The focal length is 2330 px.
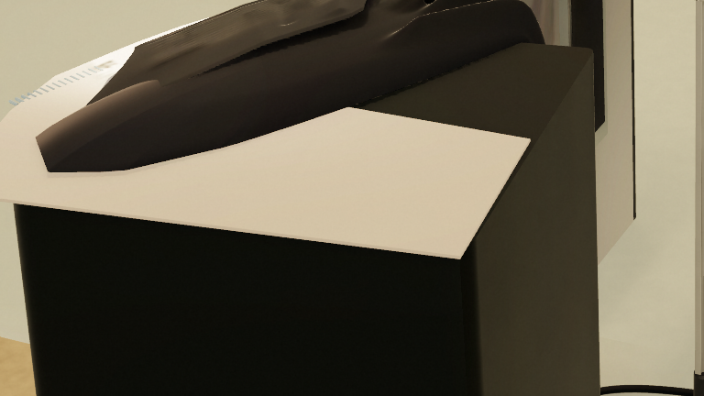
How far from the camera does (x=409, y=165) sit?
206.1 cm

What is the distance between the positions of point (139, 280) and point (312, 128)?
0.22m

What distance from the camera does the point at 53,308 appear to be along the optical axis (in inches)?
83.16

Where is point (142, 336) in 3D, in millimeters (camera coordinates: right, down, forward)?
(-188, 125, 2092)

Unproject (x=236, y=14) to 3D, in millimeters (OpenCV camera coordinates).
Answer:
(-112, -180, 2279)

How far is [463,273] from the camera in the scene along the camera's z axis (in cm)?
195.0

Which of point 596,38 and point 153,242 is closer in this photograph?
point 153,242

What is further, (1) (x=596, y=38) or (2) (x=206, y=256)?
(1) (x=596, y=38)

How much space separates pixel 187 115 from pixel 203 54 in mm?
110

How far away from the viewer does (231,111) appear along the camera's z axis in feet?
6.99

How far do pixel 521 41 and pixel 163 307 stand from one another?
46.4cm

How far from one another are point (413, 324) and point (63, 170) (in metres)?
0.35

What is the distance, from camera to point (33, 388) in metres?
2.66

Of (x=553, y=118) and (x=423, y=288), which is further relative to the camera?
(x=553, y=118)

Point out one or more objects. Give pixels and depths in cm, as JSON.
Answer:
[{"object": "black jacket", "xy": [188, 71], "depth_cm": 218.9}]

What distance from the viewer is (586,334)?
7.704ft

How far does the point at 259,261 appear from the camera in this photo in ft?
6.58

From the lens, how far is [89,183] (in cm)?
207.3
